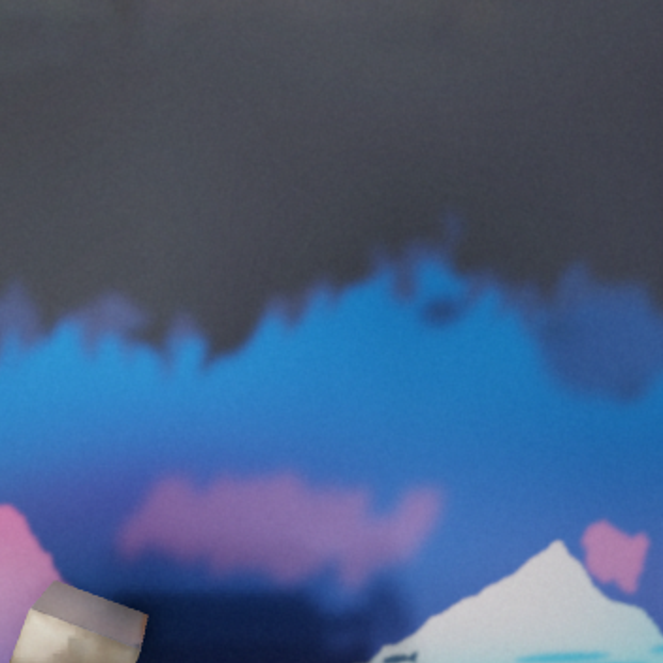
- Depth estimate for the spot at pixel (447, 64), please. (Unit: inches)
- About 14.9in
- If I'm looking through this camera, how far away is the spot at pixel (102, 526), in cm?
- About 30.5cm
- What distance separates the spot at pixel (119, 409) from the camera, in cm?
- About 31.5cm
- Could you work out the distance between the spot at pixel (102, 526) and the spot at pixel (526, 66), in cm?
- About 32.9cm
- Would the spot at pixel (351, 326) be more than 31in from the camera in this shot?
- No
